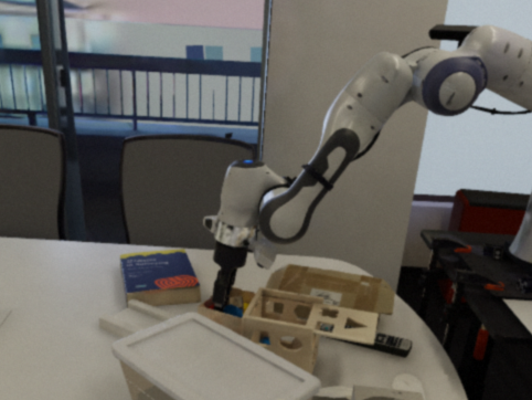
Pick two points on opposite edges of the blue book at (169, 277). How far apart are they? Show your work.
Physical span ≈ 18.6 cm
Edge pixels: (122, 281), (196, 275)
Span in the image = √((196 - 122)² + (281 - 275)²) = 74 px
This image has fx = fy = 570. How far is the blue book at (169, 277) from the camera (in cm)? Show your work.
Distance = focal length × physical span / span in the image = 570 × 18.6 / 74 = 143.3 cm
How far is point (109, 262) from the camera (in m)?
1.642
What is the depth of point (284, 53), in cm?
267.6
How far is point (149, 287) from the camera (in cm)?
140.7
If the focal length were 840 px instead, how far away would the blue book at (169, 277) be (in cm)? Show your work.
Distance = focal length × physical span / span in the image = 840 × 18.6 / 74 = 211.1 cm
